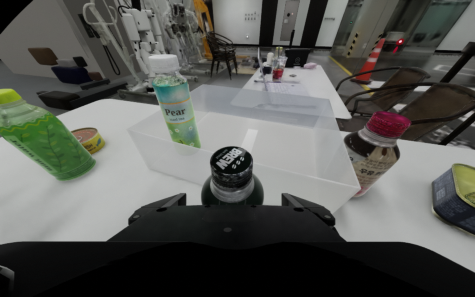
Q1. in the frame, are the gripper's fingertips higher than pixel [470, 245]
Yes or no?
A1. yes

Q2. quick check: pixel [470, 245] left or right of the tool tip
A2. right

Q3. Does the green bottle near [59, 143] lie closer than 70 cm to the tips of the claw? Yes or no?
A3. yes

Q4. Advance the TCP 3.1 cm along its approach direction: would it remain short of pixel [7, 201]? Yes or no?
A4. yes

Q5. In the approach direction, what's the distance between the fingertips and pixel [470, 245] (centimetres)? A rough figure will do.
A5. around 3 cm

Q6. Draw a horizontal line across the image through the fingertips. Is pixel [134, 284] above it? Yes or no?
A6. no

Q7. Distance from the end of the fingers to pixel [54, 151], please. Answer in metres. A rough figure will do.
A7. around 0.30 m

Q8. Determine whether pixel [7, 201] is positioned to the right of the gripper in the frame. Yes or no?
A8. no

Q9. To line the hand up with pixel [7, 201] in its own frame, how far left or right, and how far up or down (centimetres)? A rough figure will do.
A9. left 37 cm; down 3 cm

